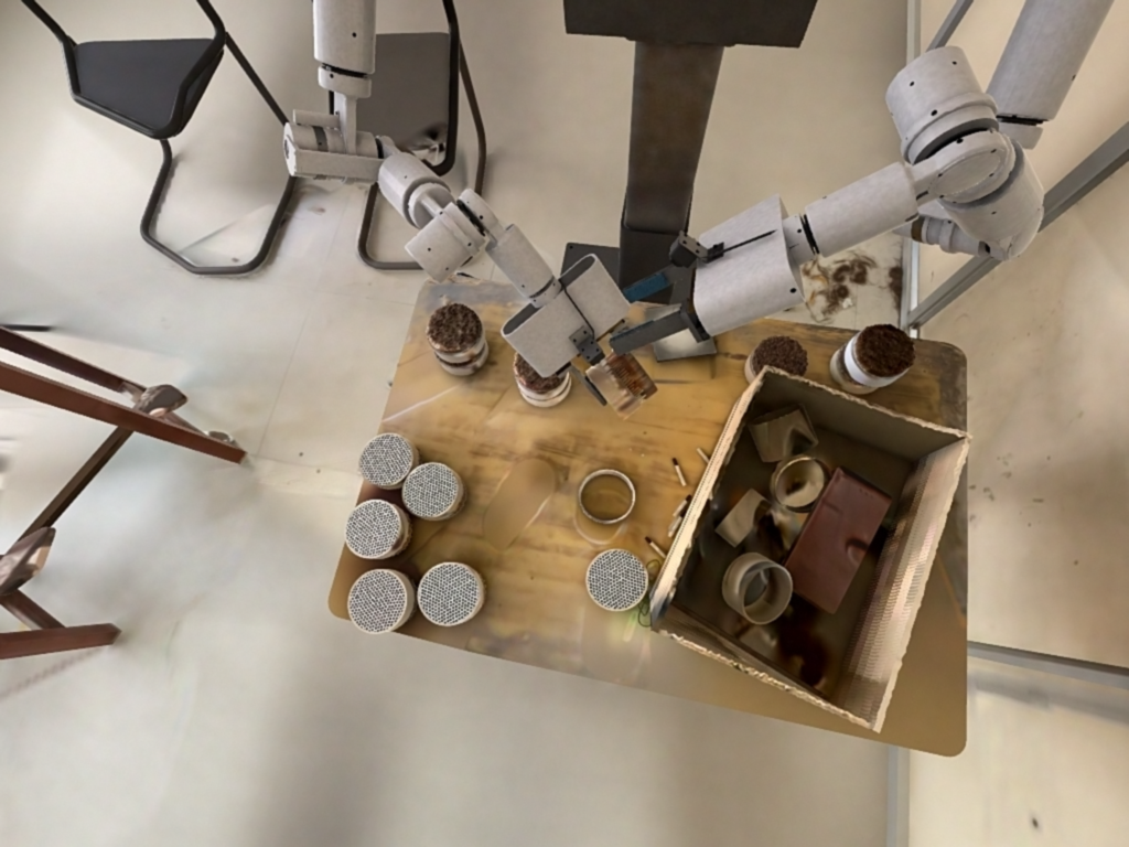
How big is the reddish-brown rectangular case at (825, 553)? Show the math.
Actual size ≈ 20.2 cm
Opposite edges: (803, 598), (864, 479)
Size in the image = √((864 - 803)² + (598 - 479)²) = 134 px
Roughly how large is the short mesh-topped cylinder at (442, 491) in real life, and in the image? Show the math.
Actual size ≈ 10.7 cm
Opposite edges: (402, 491), (466, 491)
Size in the image = 466 - 402 = 64 px
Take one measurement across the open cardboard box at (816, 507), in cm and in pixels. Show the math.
Actual size ≈ 42.8 cm
Opposite edges: (759, 679), (854, 397)
Size in the image = √((854 - 759)² + (679 - 397)²) = 298 px
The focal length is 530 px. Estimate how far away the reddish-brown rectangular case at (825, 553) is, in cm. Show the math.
Distance = focal length · actual size / size in the image = 530 · 20.2 / 134 = 79.9 cm
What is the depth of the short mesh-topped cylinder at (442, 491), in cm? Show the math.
Distance = focal length · actual size / size in the image = 530 · 10.7 / 64 = 88.6 cm
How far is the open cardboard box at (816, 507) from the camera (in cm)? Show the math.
Distance = focal length · actual size / size in the image = 530 · 42.8 / 298 = 76.1 cm
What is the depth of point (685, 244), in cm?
52.2
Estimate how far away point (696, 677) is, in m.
0.853
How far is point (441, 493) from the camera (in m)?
0.899
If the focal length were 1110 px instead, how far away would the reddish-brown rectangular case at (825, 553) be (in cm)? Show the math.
Distance = focal length · actual size / size in the image = 1110 · 20.2 / 134 = 167.3 cm
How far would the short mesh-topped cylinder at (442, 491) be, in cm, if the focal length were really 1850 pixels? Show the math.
Distance = focal length · actual size / size in the image = 1850 · 10.7 / 64 = 309.3 cm
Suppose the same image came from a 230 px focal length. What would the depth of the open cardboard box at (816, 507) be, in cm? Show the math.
Distance = focal length · actual size / size in the image = 230 · 42.8 / 298 = 33.0 cm
